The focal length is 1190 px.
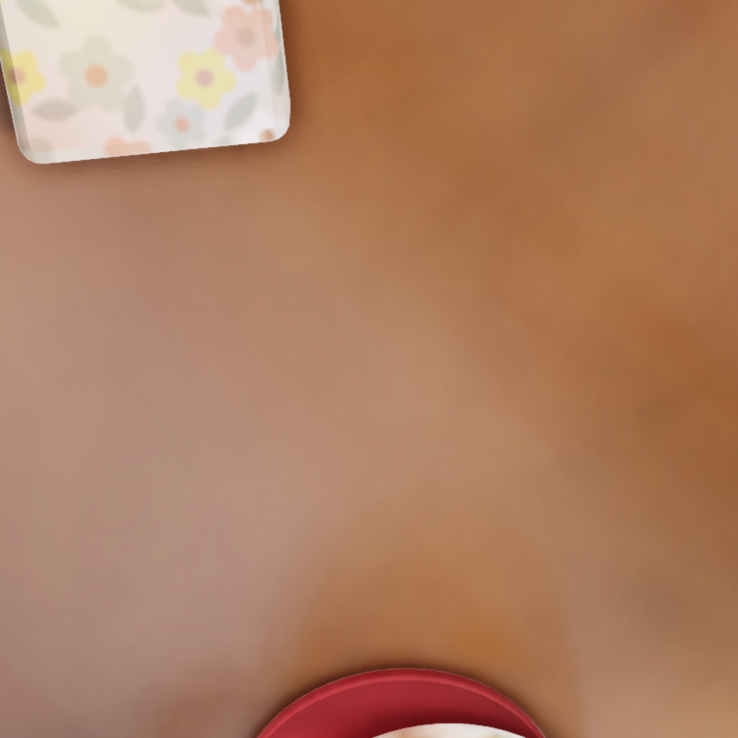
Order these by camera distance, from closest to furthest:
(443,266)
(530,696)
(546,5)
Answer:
(546,5), (443,266), (530,696)

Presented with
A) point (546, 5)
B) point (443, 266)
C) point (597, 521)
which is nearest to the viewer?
point (546, 5)

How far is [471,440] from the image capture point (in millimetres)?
287

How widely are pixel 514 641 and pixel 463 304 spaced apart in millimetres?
96

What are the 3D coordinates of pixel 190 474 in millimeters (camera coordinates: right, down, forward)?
(-43, 25, 287)

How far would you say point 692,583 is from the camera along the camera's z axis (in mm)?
307

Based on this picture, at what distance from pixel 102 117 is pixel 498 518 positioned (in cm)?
13.6

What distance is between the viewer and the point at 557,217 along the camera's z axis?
0.27m

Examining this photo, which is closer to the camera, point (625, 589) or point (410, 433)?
point (410, 433)

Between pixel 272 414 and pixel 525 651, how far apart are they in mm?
96

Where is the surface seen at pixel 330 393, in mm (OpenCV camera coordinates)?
(-9, 6, 281)

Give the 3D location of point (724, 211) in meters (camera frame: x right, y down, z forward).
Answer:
(0.080, -0.036, 0.268)

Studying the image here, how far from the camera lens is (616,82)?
0.26m

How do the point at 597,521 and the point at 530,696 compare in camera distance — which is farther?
the point at 530,696

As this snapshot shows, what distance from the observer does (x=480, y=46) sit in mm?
251

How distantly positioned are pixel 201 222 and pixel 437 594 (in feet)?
0.37

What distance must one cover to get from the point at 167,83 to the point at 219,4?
0.02 m

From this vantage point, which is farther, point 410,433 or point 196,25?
point 410,433

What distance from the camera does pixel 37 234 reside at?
26.2 cm

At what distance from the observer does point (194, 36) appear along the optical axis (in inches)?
8.96

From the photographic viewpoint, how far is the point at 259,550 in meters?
0.30

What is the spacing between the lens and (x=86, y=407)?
279mm

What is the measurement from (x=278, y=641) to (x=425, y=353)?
0.289ft
